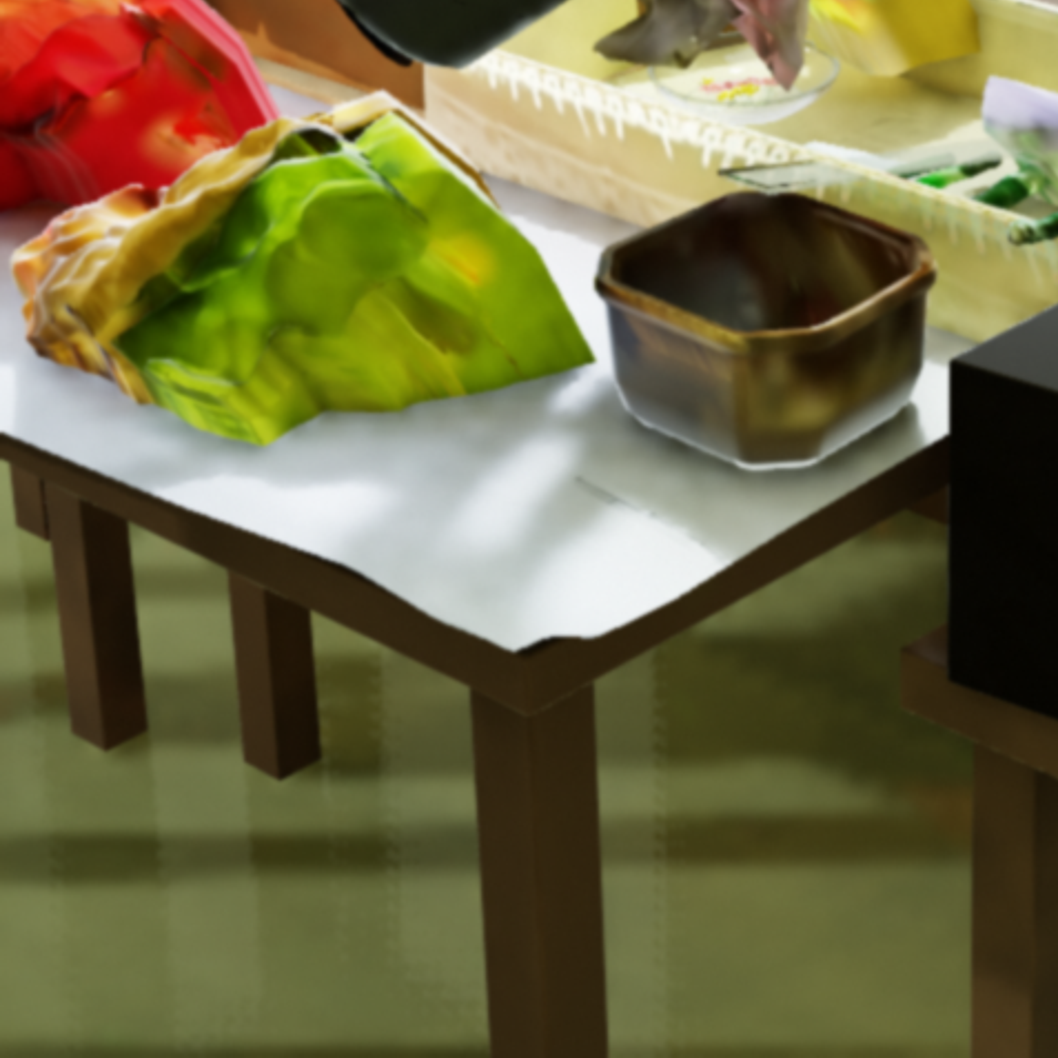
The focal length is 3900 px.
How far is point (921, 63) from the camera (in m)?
1.885
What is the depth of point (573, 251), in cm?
177.1
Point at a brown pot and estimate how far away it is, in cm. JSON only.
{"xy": [717, 342], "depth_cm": 153.9}
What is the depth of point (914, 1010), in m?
2.206
